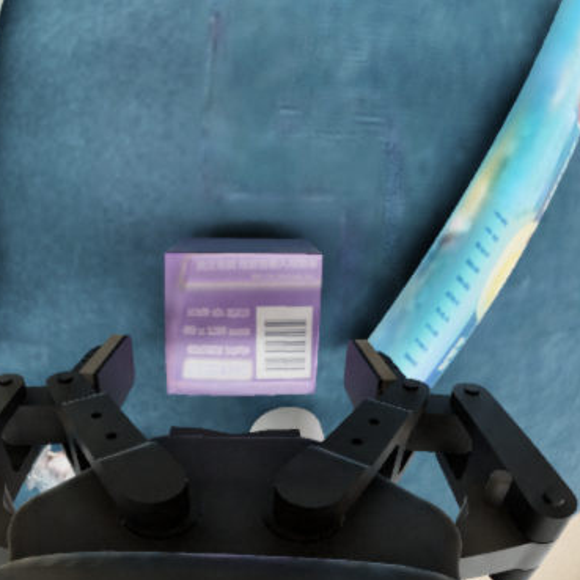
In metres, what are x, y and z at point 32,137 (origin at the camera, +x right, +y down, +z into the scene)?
(-0.144, -0.084, 0.165)

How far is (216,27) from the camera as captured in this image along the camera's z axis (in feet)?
0.534

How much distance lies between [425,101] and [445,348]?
13.4 centimetres

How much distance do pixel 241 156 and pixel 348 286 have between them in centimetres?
9.1

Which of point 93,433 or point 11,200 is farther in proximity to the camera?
point 11,200

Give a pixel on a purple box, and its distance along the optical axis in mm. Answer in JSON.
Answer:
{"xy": [236, 299], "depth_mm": 159}

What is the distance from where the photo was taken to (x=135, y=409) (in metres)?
0.217

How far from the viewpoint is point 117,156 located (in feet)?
0.576

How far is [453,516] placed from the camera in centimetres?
28.3

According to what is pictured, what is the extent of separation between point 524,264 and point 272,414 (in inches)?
7.46

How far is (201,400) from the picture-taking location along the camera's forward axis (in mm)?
219

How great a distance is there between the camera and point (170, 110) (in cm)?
17.3

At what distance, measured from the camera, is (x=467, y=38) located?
6.96 inches

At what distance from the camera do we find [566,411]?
0.879 ft

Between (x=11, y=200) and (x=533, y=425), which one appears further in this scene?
(x=533, y=425)

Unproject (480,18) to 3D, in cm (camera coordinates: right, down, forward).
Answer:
(12.3, -16.7, 17.3)

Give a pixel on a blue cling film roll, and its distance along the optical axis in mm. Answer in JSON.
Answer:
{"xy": [571, 69], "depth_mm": 148}

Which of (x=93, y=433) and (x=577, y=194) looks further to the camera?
(x=577, y=194)

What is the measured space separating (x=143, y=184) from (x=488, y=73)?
214 mm
